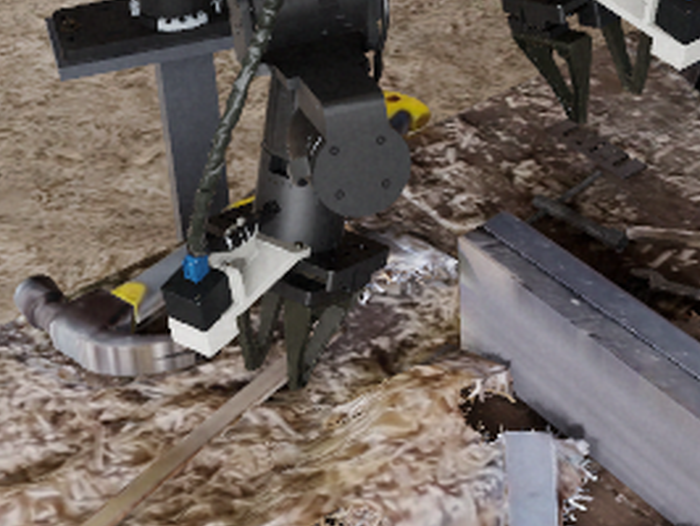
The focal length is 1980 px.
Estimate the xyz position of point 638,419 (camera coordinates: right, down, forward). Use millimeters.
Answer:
(161, 88, 1133)

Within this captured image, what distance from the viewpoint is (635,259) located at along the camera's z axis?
1.34 m

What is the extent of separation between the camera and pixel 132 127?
2.90m

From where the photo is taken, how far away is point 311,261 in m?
1.18

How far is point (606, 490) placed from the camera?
1.17m

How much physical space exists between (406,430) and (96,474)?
190 mm

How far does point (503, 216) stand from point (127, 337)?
0.821ft

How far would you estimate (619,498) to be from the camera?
1167 mm

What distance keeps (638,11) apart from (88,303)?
1.340 ft

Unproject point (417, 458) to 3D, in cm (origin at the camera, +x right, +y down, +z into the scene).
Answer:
(3.8, 11.3, 115.0)

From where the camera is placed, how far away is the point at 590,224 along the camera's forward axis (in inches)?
53.52

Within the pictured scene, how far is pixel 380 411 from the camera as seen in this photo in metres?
1.18

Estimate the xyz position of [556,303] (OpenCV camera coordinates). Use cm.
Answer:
(11.9, 2.4, 116.6)

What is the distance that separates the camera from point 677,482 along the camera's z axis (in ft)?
3.69

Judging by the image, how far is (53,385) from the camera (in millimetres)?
1266
